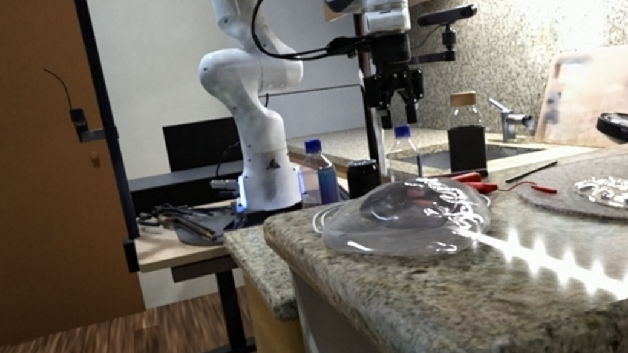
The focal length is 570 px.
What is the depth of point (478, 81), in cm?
238.9
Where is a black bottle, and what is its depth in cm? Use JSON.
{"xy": [468, 151], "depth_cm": 108.7}
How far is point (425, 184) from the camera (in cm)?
65.6
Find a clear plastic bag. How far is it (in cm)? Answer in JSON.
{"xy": [402, 214], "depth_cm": 57.2}
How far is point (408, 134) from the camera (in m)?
1.115
